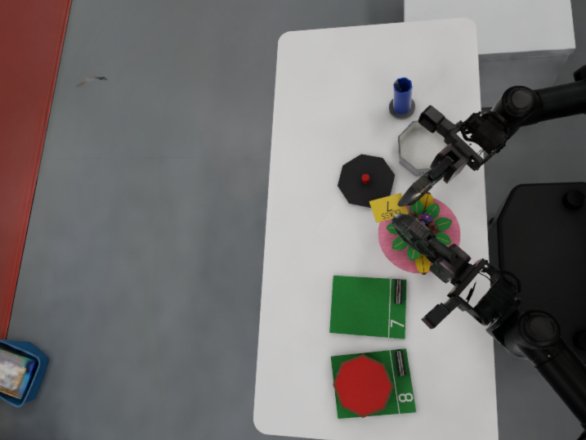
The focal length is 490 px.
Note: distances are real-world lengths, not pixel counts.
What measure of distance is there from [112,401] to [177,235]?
2.610ft

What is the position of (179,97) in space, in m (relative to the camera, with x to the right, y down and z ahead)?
(-0.589, -0.633, 2.530)

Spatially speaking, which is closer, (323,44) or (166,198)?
(323,44)

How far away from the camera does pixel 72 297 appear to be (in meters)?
2.366

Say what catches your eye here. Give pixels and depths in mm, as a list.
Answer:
- blue bin (40,370): 2253 mm
- holder (397,111): 1401 mm
- riser (352,386): 1199 mm
- lid (367,177): 1353 mm
- mat (381,307): 1283 mm

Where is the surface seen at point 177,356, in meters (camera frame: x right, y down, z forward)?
(-0.514, 0.610, 2.183)

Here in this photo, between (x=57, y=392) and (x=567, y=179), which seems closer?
(x=567, y=179)

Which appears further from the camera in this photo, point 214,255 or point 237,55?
point 237,55

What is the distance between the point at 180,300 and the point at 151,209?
1.572 ft

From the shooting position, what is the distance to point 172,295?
2.262 metres

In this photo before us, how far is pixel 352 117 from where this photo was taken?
1445mm

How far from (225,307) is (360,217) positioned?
1.045m

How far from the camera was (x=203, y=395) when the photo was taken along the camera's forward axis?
2.116 metres

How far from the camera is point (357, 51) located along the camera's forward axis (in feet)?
4.915

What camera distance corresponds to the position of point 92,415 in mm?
2196

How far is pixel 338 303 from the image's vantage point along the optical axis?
1.306m

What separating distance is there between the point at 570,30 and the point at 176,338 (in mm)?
1985

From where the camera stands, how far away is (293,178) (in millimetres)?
1431
